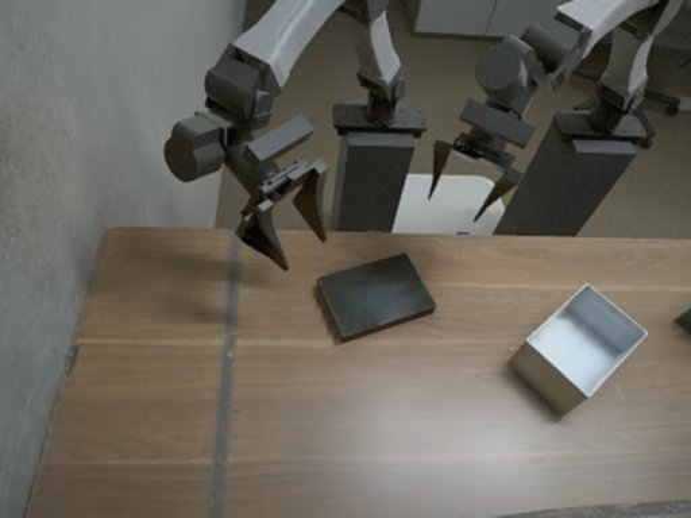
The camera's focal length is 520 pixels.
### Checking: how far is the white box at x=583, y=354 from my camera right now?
32.7 inches

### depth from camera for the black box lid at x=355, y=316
31.8 inches

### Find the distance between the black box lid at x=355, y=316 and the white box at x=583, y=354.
14.7 inches

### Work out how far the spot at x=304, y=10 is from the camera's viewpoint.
25.4 inches

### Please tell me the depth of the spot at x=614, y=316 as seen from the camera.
31.8 inches

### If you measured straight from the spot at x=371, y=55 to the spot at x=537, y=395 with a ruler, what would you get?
24.0 inches

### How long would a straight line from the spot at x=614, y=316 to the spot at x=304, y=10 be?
25.1 inches

